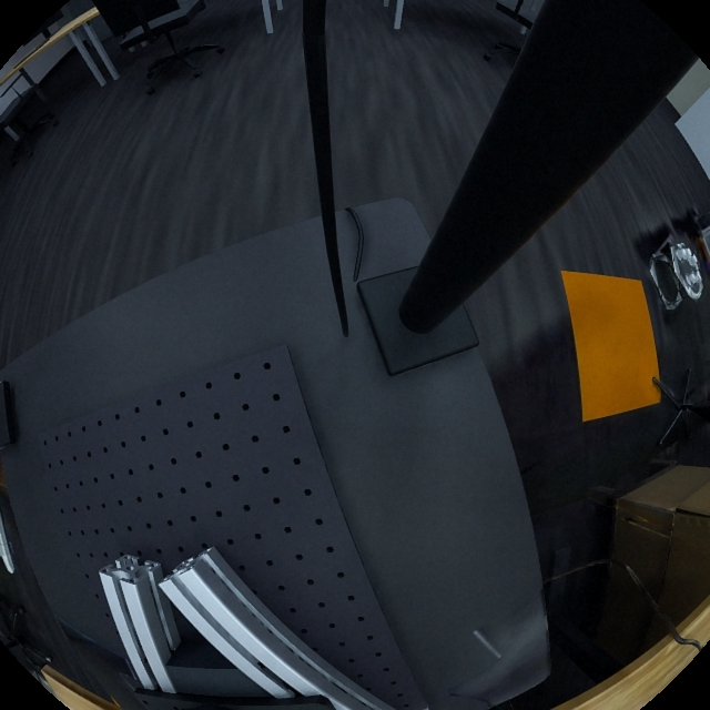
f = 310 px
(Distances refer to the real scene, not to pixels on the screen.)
spatial distance pixel 374,495 to pixel 474,413: 10.4 centimeters
nearer of pixel 472,440 and pixel 565,513: pixel 472,440
pixel 468,503 range from camera: 22.8 centimeters
pixel 531,624 depth from viewpoint: 20.3 centimeters
distance from camera to pixel 396,596: 21.2 centimeters
